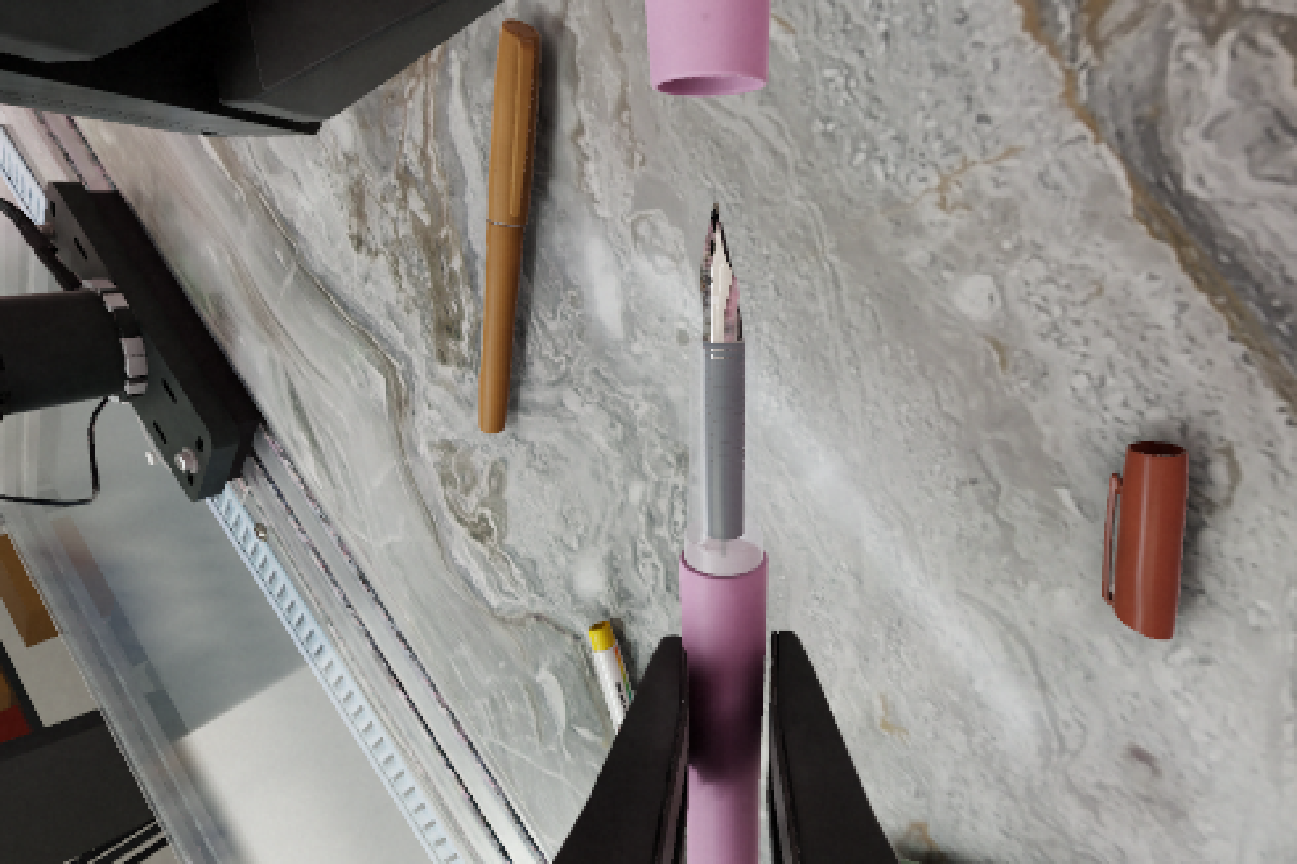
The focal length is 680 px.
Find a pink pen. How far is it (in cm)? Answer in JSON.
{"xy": [717, 854], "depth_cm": 10.1}
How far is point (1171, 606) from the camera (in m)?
0.144
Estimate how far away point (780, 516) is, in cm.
20.5
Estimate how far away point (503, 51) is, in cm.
20.1
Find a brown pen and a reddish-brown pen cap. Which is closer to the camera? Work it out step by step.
Brown pen: pixel (497, 289), depth: about 23.1 cm
Reddish-brown pen cap: pixel (1142, 595), depth: about 14.4 cm
Comparison: 14.4 < 23.1
Answer: reddish-brown pen cap
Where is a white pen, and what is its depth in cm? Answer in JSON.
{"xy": [606, 646], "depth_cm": 25.1}
